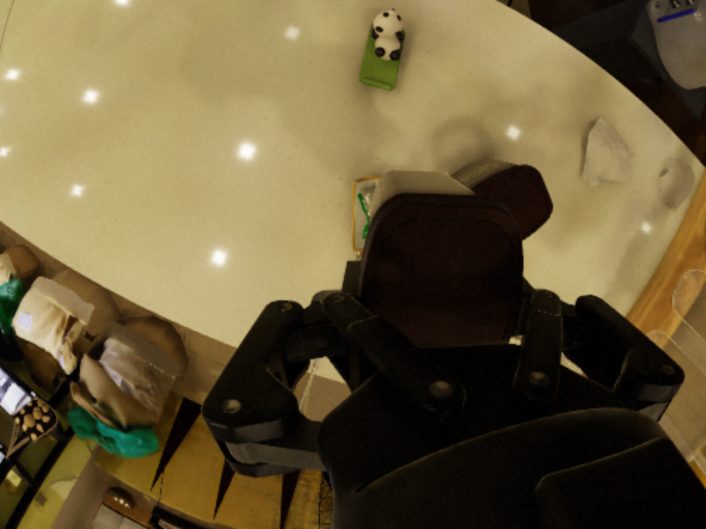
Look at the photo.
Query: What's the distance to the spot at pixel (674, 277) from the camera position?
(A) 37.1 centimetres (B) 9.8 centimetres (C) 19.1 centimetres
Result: A
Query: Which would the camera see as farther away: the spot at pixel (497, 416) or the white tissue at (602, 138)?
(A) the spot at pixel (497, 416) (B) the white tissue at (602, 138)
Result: B
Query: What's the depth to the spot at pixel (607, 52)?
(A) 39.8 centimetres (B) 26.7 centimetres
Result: A
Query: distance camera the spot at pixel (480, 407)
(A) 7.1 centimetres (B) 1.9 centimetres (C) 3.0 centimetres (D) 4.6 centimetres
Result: A
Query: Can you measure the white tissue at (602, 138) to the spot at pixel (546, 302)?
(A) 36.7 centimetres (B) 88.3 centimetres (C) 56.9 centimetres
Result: A
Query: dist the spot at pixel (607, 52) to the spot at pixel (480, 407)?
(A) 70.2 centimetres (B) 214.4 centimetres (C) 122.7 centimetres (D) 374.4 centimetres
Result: A
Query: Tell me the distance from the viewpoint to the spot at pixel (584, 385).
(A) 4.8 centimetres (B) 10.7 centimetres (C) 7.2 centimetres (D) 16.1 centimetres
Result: C
